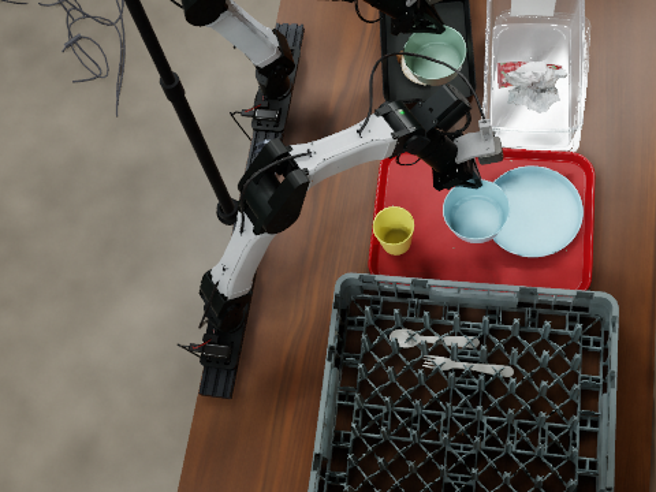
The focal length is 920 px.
Q: What is the distance between the camera and the yellow cup located at [391, 231]?
1. 3.5 feet 2. 5.8 feet
A: 2
Q: What's the straight distance from the light blue bowl located at [483, 220] over to the grey dishwasher rack located at [606, 446]?
1. 1.5 feet 2. 2.2 feet
A: 1
Q: Could you estimate how far the grey dishwasher rack located at [606, 446] is from the camera?
1. 3.1 feet 2. 5.0 feet 3. 1.9 feet 4. 8.1 feet
A: 2
Q: Of point [178, 324] and the light blue bowl located at [483, 220], which sits deeper in the scene?
1. the light blue bowl located at [483, 220] 2. point [178, 324]
A: 2
